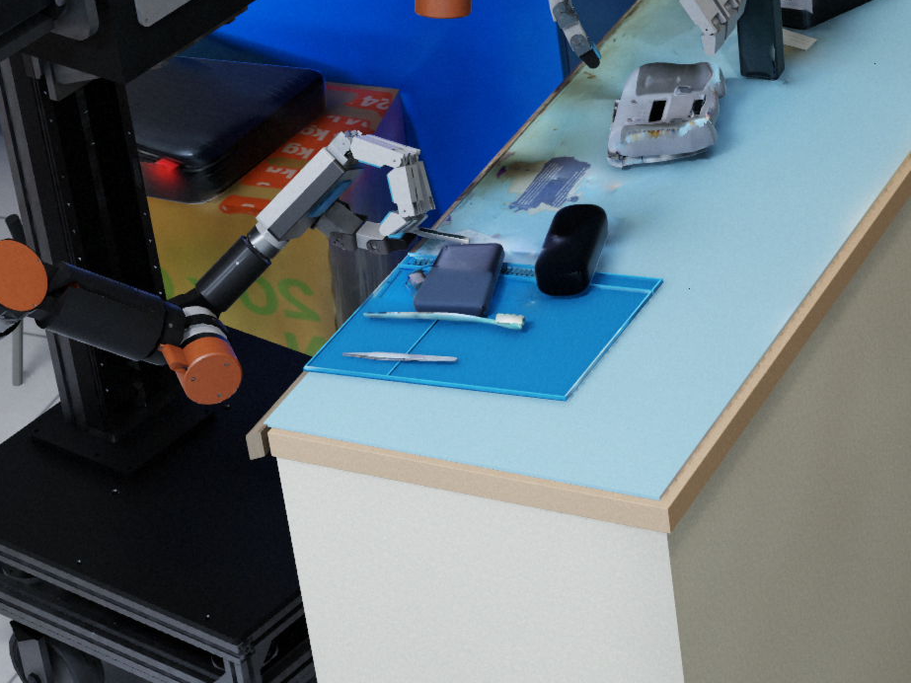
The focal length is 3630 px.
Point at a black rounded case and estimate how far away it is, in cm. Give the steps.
Location: (553, 271)
Edges: (544, 239), (598, 259)
Apparent span = sqrt((598 - 544)^2 + (259 - 239)^2) = 58 px
Actual span ≈ 6.4 cm
Depth = focal length * actual span / apparent span = 3630 * 6.4 / 58 = 400.6 cm
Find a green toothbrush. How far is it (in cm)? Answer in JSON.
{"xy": [500, 319], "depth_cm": 392.2}
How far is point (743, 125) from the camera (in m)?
4.254
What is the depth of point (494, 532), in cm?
376.6
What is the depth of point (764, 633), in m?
3.934
